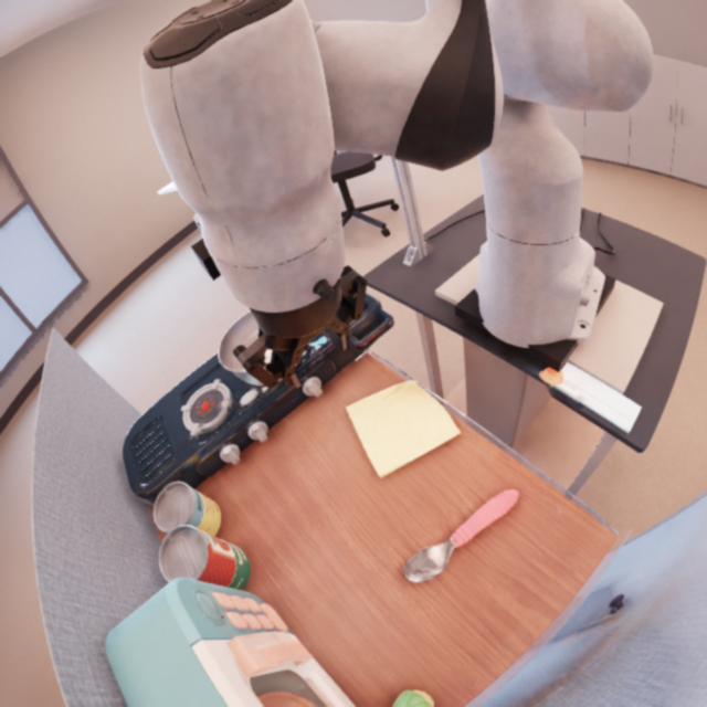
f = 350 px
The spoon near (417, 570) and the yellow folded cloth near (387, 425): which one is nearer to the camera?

the spoon

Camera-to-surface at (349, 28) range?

about 14.0 cm

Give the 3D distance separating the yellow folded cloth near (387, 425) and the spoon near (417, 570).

about 17.0 cm

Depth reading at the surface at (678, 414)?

about 86.3 cm

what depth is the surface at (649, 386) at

about 33.1 cm

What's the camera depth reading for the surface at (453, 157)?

about 17.8 cm

